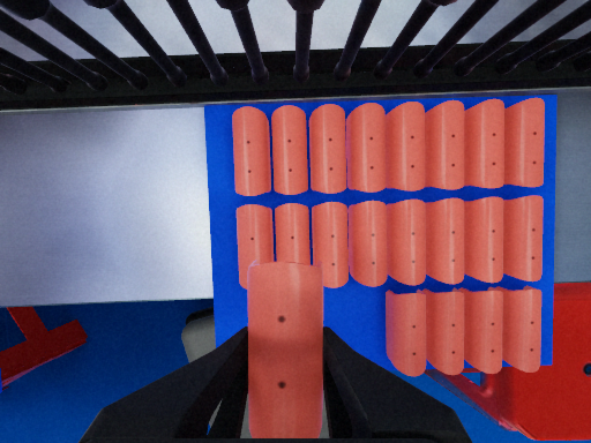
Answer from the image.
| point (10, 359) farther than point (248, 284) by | 30.8 inches. |
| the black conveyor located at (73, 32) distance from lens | 8.5 inches. |
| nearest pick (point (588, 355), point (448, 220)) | Point (448, 220). |
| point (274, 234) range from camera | 12.4 inches. |
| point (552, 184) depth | 12.4 inches. |
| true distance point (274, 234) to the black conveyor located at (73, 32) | 8.4 inches. |
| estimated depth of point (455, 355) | 11.5 inches. |
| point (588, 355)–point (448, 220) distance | 24.3 inches. |
